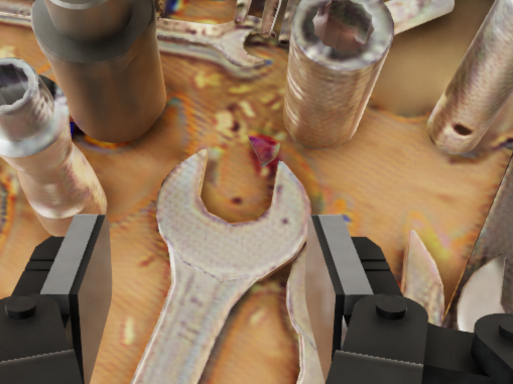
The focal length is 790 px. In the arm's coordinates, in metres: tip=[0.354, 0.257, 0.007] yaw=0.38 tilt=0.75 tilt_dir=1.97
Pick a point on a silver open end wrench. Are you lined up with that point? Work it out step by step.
Silver open end wrench: pixel (191, 326)
Spot straight below the gripper: (214, 340)
Error right in the image ~ -0.007 m
Error up in the image ~ 0.004 m
Image right, in the arm's axes = (cos(yaw), sin(yaw)) = (cos(0.38), sin(0.38)) = (0.929, 0.371)
Image up, in the arm's axes = (-sin(yaw), cos(yaw)) = (-0.371, 0.929)
Move = error right * image right + error up * image up = -0.007 * (0.929, 0.371) + 0.004 * (-0.371, 0.929) = (-0.008, 0.001) m
New position = tip + move = (0.354, 0.257) + (-0.008, 0.001) = (0.346, 0.258) m
Distance to move = sqrt((-0.008)**2 + 0.001**2) = 0.008 m
Lined up (within 0.02 m)? 0.008 < 0.02, so yes
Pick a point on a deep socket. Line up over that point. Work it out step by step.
Deep socket: pixel (324, 53)
Spot straight below the gripper: (214, 340)
Error right in the image ~ 0.033 m
Error up in the image ~ 0.073 m
Image right, in the arm's axes = (cos(yaw), sin(yaw)) = (cos(0.38), sin(0.38)) = (0.929, 0.371)
Image up, in the arm's axes = (-sin(yaw), cos(yaw)) = (-0.371, 0.929)
Move = error right * image right + error up * image up = 0.033 * (0.929, 0.371) + 0.073 * (-0.371, 0.929) = (0.004, 0.080) m
New position = tip + move = (0.354, 0.257) + (0.004, 0.080) = (0.358, 0.337) m
Distance to move = sqrt(0.004**2 + 0.080**2) = 0.080 m
Lined up to begin with (within 0.02 m)? 0.080 >= 0.02, so no
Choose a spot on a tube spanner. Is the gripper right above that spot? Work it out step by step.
Tube spanner: pixel (480, 69)
Spot straight below the gripper: (214, 340)
Error right in the image ~ 0.080 m
Error up in the image ~ 0.071 m
Image right, in the arm's axes = (cos(yaw), sin(yaw)) = (cos(0.38), sin(0.38)) = (0.929, 0.371)
Image up, in the arm's axes = (-sin(yaw), cos(yaw)) = (-0.371, 0.929)
Move = error right * image right + error up * image up = 0.080 * (0.929, 0.371) + 0.071 * (-0.371, 0.929) = (0.048, 0.096) m
New position = tip + move = (0.354, 0.257) + (0.048, 0.096) = (0.402, 0.353) m
Distance to move = sqrt(0.048**2 + 0.096**2) = 0.107 m
Lined up (within 0.02 m)? 0.107 >= 0.02, so no
